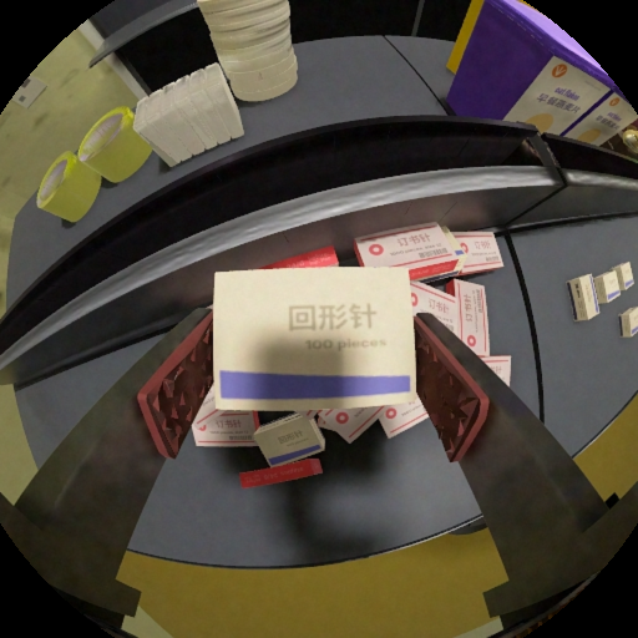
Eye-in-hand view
Planning a pinch grasp on the cream box at (258, 332): how wide is it, in centimeters? Number only.
=> 3.6
Please report the distance between the lens and the yellow tape roll at (70, 178). Use centimeters. Number only.
=> 20.0
Work out how long the cream box at (258, 332) is. Use centimeters. Number only.
=> 5.2
